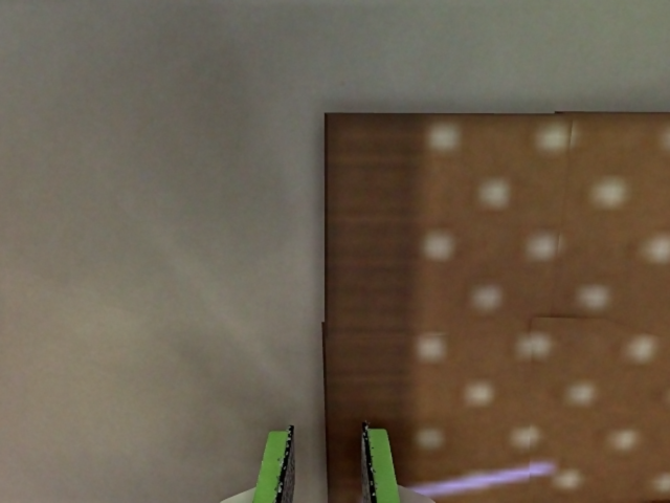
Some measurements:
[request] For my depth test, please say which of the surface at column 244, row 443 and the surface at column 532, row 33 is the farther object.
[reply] The surface at column 244, row 443
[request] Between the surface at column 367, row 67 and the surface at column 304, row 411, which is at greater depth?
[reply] The surface at column 304, row 411
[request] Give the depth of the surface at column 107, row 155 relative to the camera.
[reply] Approx. 126mm
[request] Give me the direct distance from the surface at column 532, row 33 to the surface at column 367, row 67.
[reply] Approx. 54mm
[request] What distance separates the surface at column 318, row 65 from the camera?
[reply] Approx. 121mm
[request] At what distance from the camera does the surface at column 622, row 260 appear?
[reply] Approx. 125mm
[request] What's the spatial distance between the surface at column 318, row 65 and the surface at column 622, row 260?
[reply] Approx. 121mm
